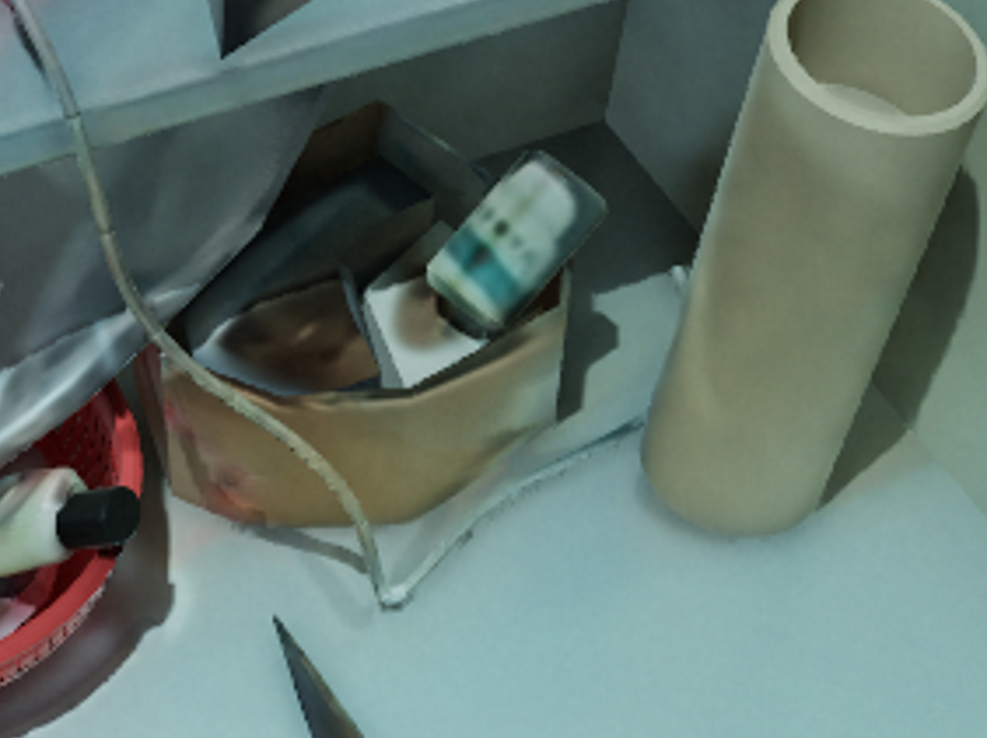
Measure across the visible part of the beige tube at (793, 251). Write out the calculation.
Physical span ≈ 6.5 cm
Endpoints: (704, 224), (906, 287)
Span in pixels = √((906 - 704)² + (287 - 224)²) = 212 px
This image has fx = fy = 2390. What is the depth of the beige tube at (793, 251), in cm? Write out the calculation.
Depth = focal length × physical span / span in pixels = 2390 × 6.5 / 212 = 73.3 cm
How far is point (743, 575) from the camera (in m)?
0.81
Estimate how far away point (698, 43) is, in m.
0.86
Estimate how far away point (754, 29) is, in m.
0.83
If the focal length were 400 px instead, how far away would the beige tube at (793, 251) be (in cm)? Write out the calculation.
Depth = focal length × physical span / span in pixels = 400 × 6.5 / 212 = 12.3 cm
